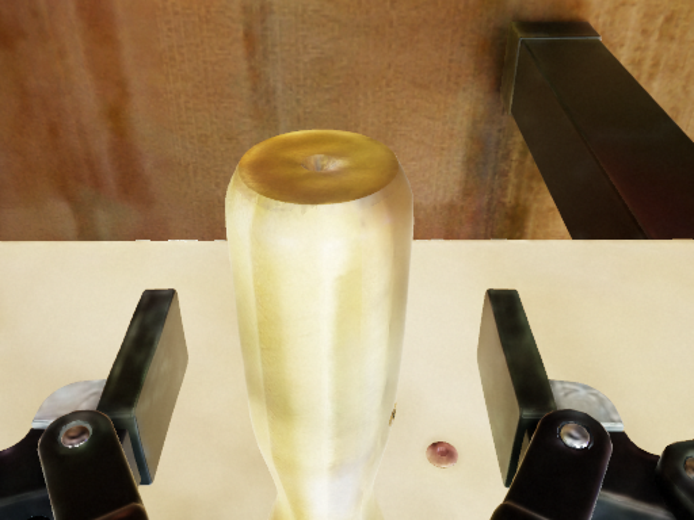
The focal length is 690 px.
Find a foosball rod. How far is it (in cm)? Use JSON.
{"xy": [351, 225], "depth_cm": 11.4}
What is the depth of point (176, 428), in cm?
31.8
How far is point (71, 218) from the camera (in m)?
1.091
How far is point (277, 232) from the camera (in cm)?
11.4
